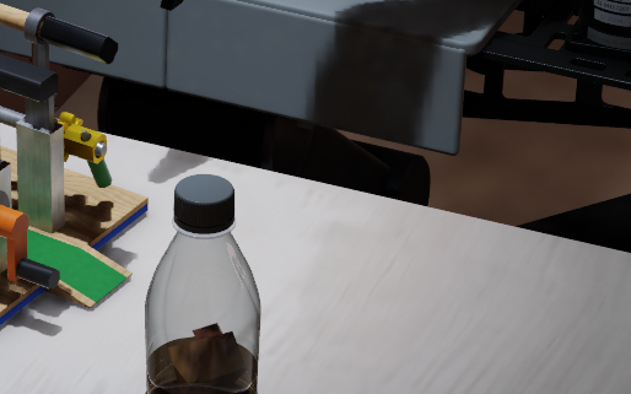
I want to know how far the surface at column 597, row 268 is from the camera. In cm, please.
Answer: 198 centimetres.
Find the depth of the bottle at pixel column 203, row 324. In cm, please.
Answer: 161 centimetres.
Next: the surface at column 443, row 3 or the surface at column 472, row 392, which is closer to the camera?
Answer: The surface at column 472, row 392.
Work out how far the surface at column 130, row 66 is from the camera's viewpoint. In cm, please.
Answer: 232 centimetres.
